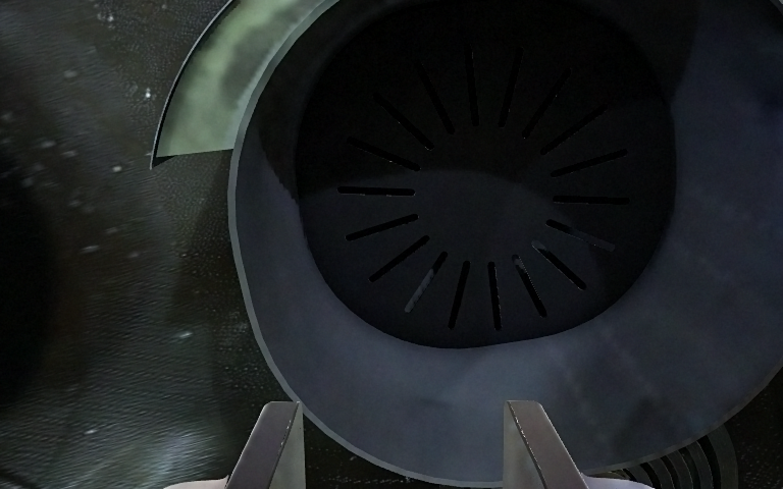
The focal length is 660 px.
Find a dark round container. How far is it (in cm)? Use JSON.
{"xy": [486, 219], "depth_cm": 34.2}
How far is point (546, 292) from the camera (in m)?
0.352
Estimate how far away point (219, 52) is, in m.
0.206
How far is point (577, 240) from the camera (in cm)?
34.4
